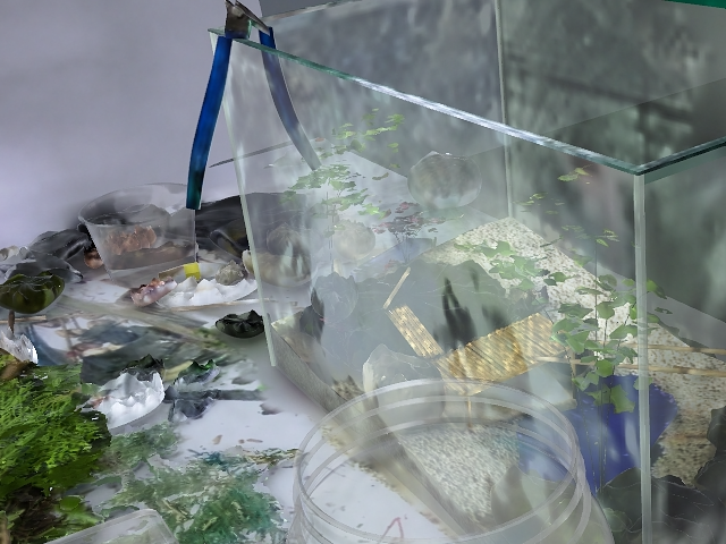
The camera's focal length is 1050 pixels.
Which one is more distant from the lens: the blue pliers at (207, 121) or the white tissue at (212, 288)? The white tissue.
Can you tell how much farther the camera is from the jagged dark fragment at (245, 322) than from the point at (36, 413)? 18.2 cm.
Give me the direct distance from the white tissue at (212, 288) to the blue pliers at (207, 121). 28.2 cm.
